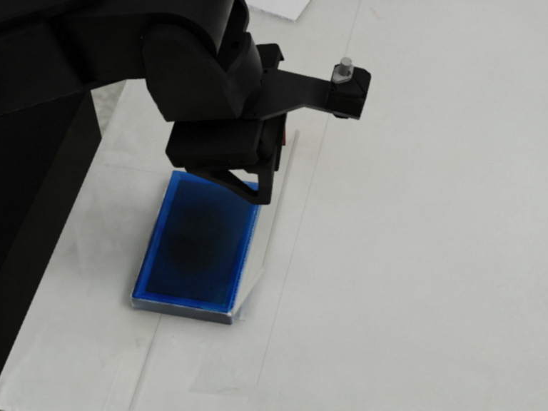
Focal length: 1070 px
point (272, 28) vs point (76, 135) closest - Point (272, 28).
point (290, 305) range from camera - 0.875 meters.
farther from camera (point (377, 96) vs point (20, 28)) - Point (377, 96).
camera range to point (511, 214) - 0.924 meters.
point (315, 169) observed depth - 0.958 meters.
